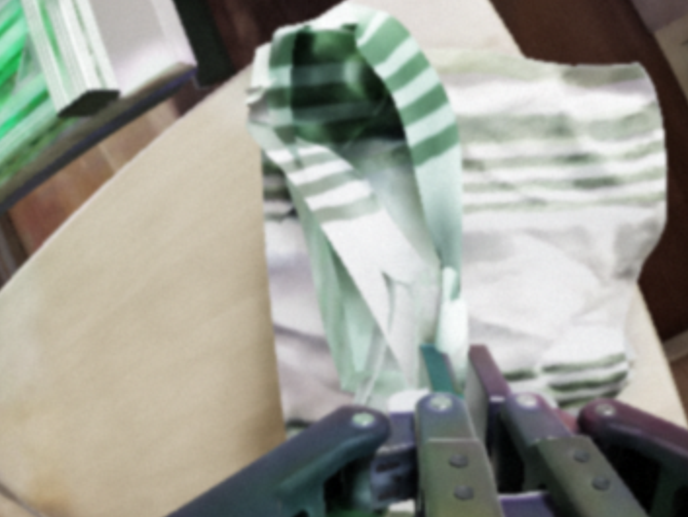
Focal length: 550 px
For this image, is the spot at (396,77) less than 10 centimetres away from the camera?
No

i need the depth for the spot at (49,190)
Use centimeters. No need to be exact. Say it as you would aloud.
One hundred forty-three centimetres

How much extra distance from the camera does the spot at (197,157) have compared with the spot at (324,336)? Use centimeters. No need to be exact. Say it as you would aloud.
Ten centimetres

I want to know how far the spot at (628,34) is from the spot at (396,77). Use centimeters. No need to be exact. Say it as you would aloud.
One hundred twelve centimetres

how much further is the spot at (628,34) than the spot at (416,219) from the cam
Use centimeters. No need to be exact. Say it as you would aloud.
Eighty-four centimetres

